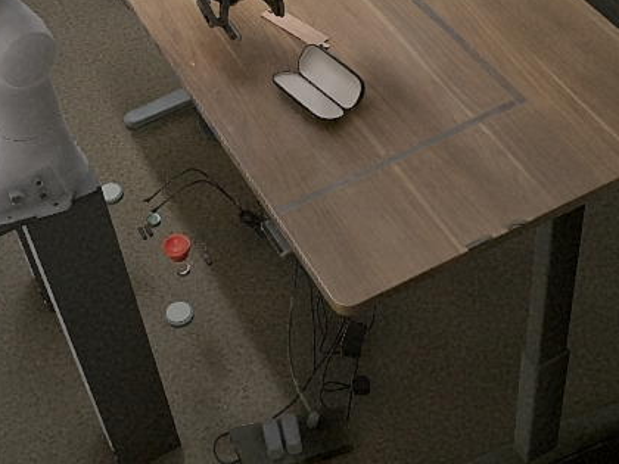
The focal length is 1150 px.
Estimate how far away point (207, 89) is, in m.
2.081
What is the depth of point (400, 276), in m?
1.736
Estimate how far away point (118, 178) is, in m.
3.150
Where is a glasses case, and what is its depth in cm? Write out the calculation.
Location: (344, 83)
Edges: (300, 107), (341, 61)
Size in pixels = sqrt((341 - 300)^2 + (107 - 61)^2) = 62 px
True size: about 11.3 cm
Depth = focal length * true size / size in pixels = 1150 * 11.3 / 62 = 209.6 cm
